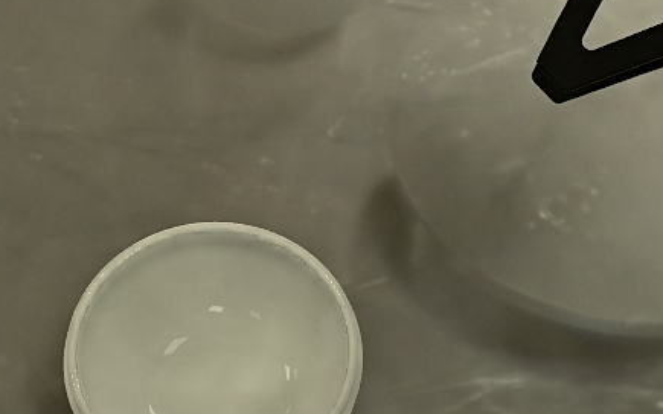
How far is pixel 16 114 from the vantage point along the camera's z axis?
618 mm

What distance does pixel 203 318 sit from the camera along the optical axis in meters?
0.542

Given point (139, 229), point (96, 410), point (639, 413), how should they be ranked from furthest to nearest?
1. point (139, 229)
2. point (639, 413)
3. point (96, 410)

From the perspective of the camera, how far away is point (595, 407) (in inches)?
21.19

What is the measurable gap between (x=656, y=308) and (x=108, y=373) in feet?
0.820

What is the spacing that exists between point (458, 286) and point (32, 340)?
0.199 meters

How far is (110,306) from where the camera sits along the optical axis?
519mm

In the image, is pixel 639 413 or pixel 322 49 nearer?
pixel 639 413

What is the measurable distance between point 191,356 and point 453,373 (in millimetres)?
117

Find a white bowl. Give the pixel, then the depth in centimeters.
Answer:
[272,361], 53.5 centimeters

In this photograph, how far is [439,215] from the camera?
591mm

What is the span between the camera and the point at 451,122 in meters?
0.623

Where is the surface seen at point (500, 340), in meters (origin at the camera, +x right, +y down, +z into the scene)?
(0.075, 0.060, 0.554)

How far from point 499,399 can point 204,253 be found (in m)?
0.144

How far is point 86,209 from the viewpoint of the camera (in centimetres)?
58.6

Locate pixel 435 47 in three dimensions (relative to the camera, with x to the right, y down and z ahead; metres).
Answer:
(0.055, -0.086, 0.652)

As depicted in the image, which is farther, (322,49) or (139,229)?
(322,49)

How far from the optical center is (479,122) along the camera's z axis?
24.56 inches
